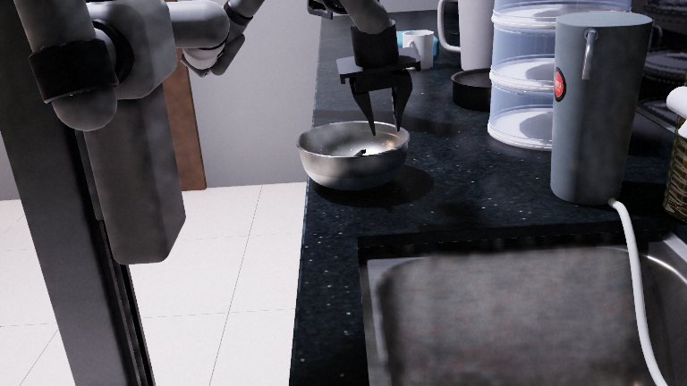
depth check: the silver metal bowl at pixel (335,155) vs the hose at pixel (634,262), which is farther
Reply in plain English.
I think the silver metal bowl.
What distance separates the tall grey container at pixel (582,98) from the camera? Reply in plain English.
Estimated at 795 mm.
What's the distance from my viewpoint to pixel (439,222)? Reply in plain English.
Estimated at 838 mm.
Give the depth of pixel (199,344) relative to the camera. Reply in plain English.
2029 mm or so.
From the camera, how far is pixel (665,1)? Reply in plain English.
992 mm, roughly.
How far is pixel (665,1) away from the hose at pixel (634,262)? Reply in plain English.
Looks like 484 mm.
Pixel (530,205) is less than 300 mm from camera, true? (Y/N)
N
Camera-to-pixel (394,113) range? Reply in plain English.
It's roughly 818 mm from the lens.
